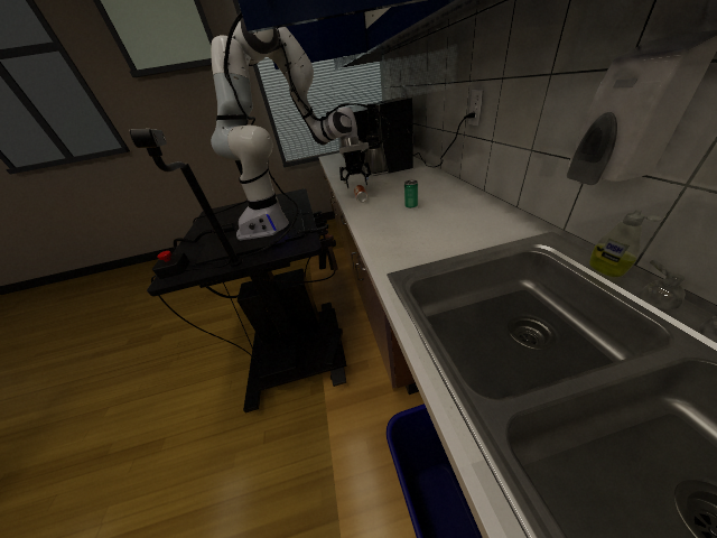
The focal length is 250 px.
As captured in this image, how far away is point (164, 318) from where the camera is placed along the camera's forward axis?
2.045 meters

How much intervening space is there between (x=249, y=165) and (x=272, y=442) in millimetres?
1243

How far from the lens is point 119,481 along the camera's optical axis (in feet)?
3.790

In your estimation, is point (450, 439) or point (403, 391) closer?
point (450, 439)

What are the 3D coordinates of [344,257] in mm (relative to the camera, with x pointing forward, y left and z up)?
(2397, 135, 114)

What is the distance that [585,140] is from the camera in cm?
56.4

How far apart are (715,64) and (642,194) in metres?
0.235

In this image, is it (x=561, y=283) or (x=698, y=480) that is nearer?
(x=698, y=480)

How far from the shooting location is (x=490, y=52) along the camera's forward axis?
35.21 inches

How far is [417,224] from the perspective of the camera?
3.117 ft

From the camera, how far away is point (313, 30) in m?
1.079

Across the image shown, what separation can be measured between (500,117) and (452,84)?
1.243 feet

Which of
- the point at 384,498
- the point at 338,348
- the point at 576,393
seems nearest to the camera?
the point at 576,393

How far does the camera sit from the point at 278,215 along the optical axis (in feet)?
3.397

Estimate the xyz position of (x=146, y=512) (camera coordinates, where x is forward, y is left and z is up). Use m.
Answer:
(1.048, 0.897, -1.030)

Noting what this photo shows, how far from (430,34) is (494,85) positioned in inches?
22.88

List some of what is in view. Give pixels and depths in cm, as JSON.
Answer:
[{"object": "cabinet door", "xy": [387, 333], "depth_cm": 96.3}, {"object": "grey dispenser panel", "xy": [604, 140], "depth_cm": 52.9}, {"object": "yellow dish soap bottle", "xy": [610, 248], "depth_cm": 57.6}]

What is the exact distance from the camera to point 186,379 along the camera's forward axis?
1.547 m
